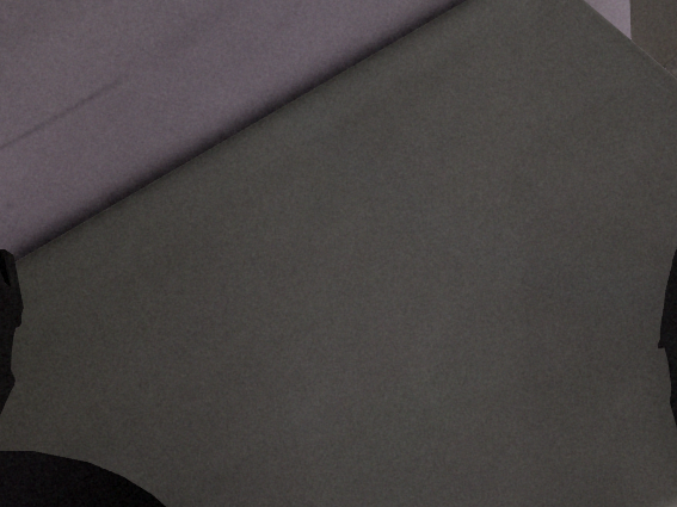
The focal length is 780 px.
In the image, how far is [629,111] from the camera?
0.619ft

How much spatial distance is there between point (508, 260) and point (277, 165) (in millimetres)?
75

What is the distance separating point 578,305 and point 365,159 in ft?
0.238

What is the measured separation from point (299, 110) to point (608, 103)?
0.087m

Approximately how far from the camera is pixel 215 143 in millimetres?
236

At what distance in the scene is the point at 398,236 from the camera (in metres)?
0.192

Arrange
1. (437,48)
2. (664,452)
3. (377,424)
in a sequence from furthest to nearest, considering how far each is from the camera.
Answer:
(437,48)
(377,424)
(664,452)

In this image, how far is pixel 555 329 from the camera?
0.164m

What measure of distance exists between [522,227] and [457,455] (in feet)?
0.185

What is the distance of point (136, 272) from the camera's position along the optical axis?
216 millimetres

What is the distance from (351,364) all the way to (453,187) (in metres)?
0.052

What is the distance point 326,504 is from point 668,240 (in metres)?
0.093

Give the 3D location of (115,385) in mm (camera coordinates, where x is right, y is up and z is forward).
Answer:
(-54, -33, 197)

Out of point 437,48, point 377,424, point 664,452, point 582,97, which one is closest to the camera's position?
point 664,452

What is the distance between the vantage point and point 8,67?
0.643ft

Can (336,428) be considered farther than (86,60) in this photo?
No

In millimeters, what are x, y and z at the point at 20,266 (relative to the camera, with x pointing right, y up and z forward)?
(-91, -4, 233)

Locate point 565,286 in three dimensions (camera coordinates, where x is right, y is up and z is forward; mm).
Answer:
(50, -7, 169)

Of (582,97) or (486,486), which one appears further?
(582,97)

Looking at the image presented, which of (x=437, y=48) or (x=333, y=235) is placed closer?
(x=333, y=235)

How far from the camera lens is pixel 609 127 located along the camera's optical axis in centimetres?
18.8

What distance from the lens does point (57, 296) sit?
0.221 meters

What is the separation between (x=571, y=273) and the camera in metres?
0.170
